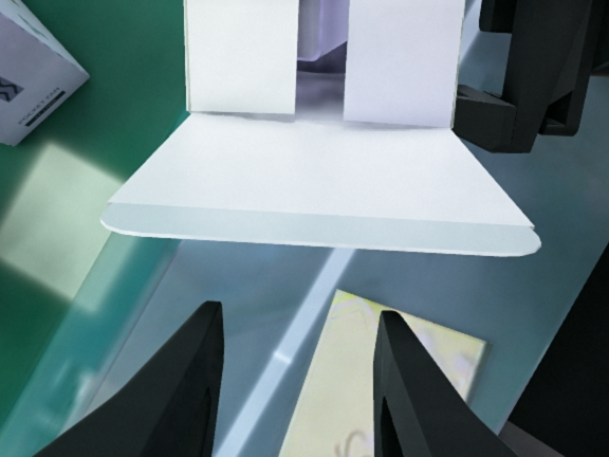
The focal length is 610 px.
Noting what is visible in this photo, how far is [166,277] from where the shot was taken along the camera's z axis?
1.349 feet

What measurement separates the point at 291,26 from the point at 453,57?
4.3 centimetres

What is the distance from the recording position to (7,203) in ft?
1.367

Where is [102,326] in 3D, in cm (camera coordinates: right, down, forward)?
(-13.7, 6.6, 41.1)

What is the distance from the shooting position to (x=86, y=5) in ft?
1.364

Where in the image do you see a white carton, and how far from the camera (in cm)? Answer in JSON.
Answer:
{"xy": [387, 141], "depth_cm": 14.7}

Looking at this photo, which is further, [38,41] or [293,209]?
[38,41]

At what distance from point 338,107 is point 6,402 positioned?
350 millimetres

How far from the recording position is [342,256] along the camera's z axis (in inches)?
16.12

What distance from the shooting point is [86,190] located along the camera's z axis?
0.416 m

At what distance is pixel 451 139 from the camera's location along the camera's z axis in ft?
0.501

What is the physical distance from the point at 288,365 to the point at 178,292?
0.089 meters

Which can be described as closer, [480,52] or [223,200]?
[223,200]

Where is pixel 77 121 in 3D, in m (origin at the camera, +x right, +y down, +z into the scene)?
(-0.155, -0.073, 0.416)

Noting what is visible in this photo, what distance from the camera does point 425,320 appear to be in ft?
1.341

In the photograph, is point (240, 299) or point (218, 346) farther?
point (240, 299)

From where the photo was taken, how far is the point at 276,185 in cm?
11.1

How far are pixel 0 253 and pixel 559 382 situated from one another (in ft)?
2.620
